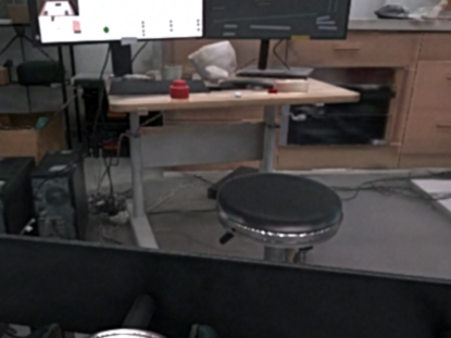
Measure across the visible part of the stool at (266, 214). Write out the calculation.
True size ≈ 30.3 cm
Endpoints: (216, 209), (341, 223)
Size in pixels = sqrt((341 - 216)^2 + (223 - 209)^2) = 126 px
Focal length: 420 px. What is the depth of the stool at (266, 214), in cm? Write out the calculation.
Depth = focal length * true size / size in pixels = 420 * 30.3 / 126 = 101.0 cm
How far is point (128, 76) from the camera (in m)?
1.600
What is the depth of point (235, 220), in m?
1.010
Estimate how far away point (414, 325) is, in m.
0.090
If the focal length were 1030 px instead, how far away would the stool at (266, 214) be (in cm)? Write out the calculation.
Depth = focal length * true size / size in pixels = 1030 * 30.3 / 126 = 247.7 cm
